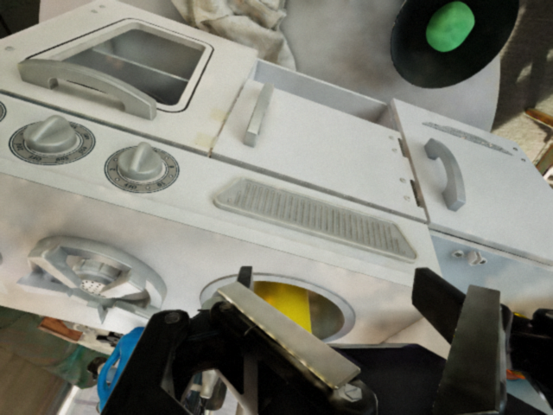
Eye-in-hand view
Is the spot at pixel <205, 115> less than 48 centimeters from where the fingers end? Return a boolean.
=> True
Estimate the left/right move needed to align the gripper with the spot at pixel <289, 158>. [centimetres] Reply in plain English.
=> I need to move sideways to line up with the spot at pixel <289, 158>, and the move is 1.5 centimeters left.
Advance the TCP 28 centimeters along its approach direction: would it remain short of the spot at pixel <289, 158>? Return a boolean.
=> False
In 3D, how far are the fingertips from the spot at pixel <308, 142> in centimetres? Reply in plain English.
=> Measured at the fingertips, my distance to the spot at pixel <308, 142> is 21.5 centimeters.
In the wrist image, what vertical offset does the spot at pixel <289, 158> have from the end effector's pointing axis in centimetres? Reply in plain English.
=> In the wrist view, the vertical jog that puts the tool tip in line with the spot at pixel <289, 158> is 5.8 centimeters up.
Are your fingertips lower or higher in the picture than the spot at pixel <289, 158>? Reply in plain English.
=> In the picture, the fingertips appear lower than the spot at pixel <289, 158>.
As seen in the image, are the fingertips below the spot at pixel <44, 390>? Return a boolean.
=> False.
